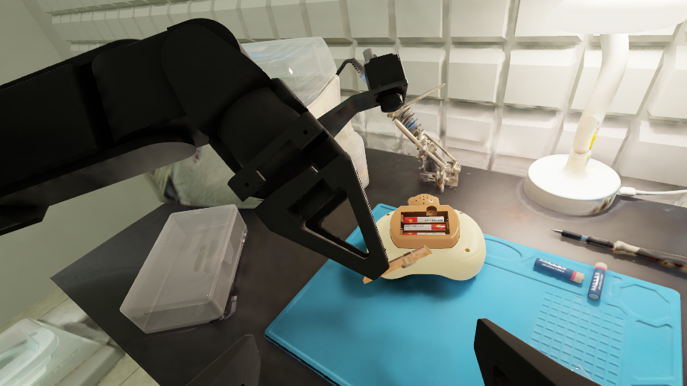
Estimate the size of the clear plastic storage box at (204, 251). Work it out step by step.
Physical size ~ 16.8 cm
Opposite edges: (162, 330), (230, 204)
Apparent size = sqrt((230 - 162)**2 + (330 - 204)**2) = 143 px
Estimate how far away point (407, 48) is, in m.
0.482
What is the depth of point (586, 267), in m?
0.322
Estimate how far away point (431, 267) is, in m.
0.327
